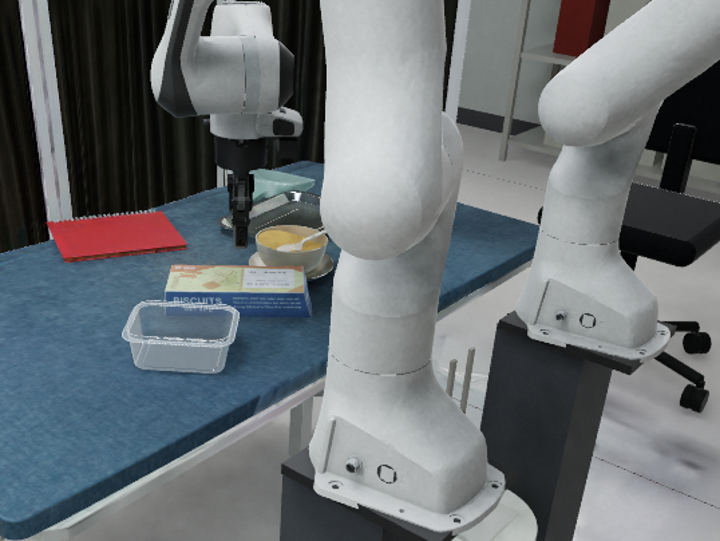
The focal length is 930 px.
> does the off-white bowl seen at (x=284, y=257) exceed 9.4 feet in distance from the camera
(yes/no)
No
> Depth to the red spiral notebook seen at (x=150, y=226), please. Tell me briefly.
The camera is 5.4 feet from the red spiral notebook seen at (x=150, y=226).
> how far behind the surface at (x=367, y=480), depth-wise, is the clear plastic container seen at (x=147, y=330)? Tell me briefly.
Estimated 1.0 feet.
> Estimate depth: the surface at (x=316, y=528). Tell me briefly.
Roughly 3.4 feet.
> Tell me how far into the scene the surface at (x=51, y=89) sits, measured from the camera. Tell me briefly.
The camera is 5.4 feet from the surface at (x=51, y=89).
